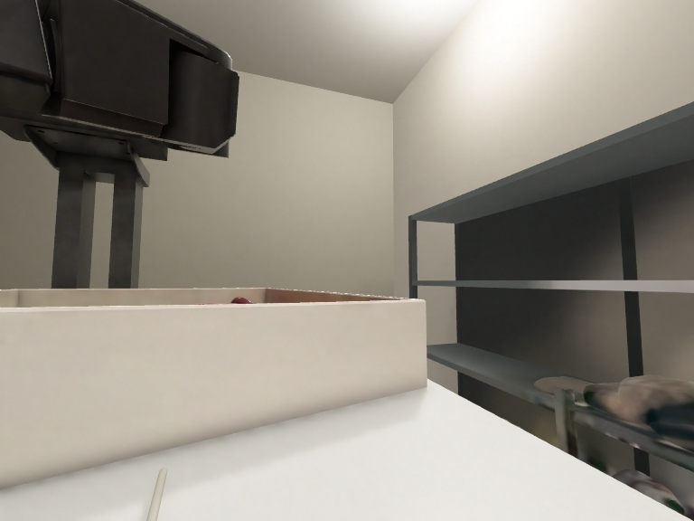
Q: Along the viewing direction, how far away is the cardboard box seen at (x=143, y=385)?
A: about 92 millimeters
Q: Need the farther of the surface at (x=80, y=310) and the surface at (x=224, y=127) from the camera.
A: the surface at (x=224, y=127)
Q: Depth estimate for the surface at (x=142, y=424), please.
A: about 91 millimeters
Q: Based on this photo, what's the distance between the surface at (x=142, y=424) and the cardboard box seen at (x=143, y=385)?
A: about 12 millimeters
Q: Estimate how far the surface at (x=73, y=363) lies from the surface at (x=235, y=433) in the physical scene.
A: about 54 millimeters
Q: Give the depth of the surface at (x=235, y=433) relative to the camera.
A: about 105 millimeters
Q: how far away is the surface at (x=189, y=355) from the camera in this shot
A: about 99 millimeters
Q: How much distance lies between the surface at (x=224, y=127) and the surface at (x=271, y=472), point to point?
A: about 348 millimeters
